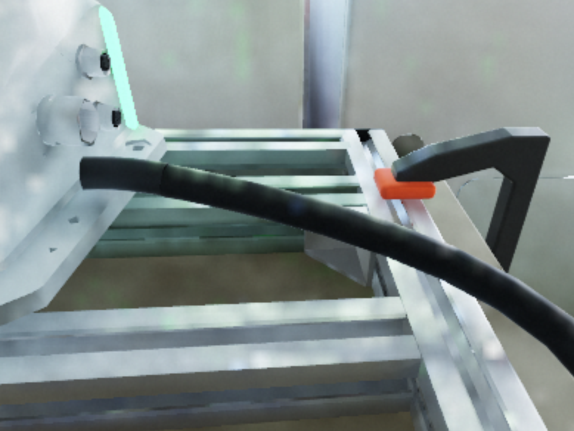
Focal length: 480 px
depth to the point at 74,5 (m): 0.25
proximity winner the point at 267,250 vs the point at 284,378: point at 284,378
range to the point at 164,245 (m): 0.31
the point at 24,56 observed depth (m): 0.21
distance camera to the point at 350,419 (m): 0.22
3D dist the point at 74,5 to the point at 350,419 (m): 0.24
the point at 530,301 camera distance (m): 0.19
